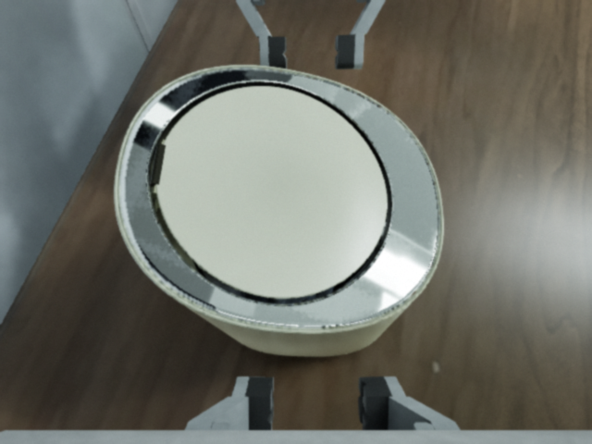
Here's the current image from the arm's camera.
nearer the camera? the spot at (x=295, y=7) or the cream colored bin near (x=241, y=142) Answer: cream colored bin near (x=241, y=142)
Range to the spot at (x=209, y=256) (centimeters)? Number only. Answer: 15.3
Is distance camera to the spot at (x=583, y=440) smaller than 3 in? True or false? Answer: False.
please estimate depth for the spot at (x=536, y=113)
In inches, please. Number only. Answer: 13.9
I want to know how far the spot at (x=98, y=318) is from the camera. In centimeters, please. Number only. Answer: 28.7
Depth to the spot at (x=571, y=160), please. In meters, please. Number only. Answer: 0.335
